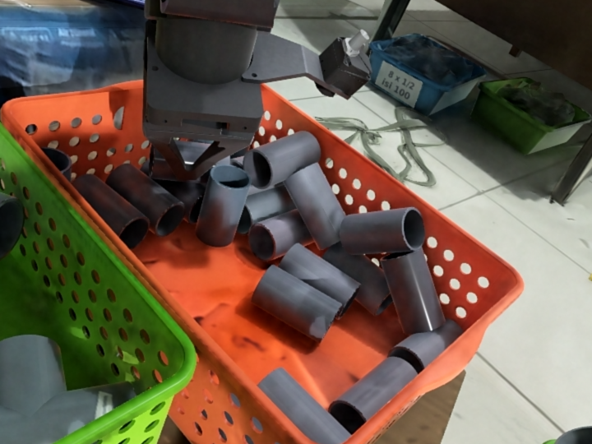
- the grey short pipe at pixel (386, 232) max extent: 61 mm
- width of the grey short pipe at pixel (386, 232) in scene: 30 mm
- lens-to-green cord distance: 1322 mm
